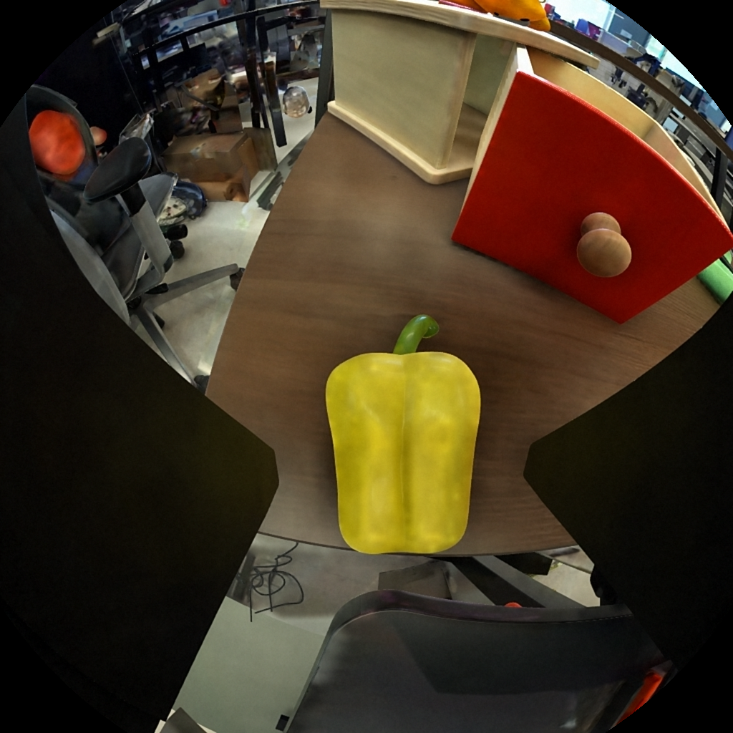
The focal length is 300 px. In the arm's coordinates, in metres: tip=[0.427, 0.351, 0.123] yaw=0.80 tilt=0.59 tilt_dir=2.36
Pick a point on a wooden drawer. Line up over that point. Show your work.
Wooden drawer: at (568, 208)
Where the gripper would land: (397, 468)
Error right in the picture ≈ 0.069 m
Error up in the picture ≈ 0.090 m
Picture right, in the arm's axes = (cos(yaw), sin(yaw)) = (cos(0.80), sin(0.80)) = (0.697, 0.717)
Picture up, in the arm's axes = (-sin(yaw), cos(yaw)) = (-0.717, 0.697)
Move = error right · picture right + error up · picture up = 0.069 · (0.697, 0.717) + 0.090 · (-0.717, 0.697) = (-0.016, 0.112) m
Target = tip + move = (0.427, 0.351) + (-0.016, 0.112) = (0.411, 0.463) m
Length of the move = √((-0.016)² + 0.112²) = 0.113 m
Lined up before moving (within 0.02 m)? 0.113 ≥ 0.02, so no
